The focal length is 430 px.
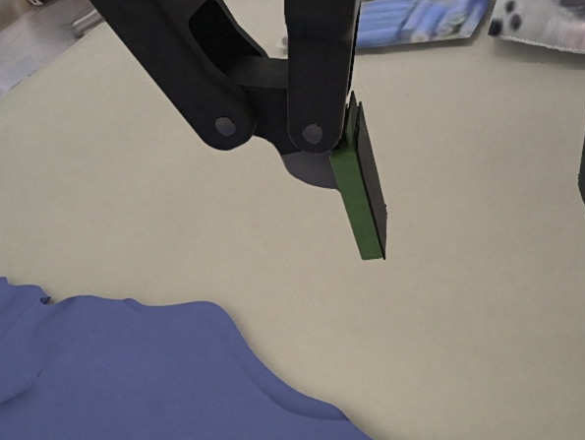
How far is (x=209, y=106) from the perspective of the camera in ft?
0.311

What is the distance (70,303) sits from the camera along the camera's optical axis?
1.057 ft

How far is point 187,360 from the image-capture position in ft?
0.797

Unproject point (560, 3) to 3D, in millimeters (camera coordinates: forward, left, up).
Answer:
(315, -187, 147)

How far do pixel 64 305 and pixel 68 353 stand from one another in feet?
0.167

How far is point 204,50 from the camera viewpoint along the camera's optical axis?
0.352ft

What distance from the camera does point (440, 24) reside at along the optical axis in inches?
15.88

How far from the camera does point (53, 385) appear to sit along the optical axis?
263mm

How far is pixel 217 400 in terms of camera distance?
0.217 m

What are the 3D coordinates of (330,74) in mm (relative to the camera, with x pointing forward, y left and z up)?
(85, -7, 27)

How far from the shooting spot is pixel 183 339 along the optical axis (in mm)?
256

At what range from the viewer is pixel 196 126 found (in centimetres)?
9.9

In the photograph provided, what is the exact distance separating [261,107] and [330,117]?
0.017 m

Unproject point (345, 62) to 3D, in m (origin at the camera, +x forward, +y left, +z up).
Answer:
(0.084, -0.010, 0.028)
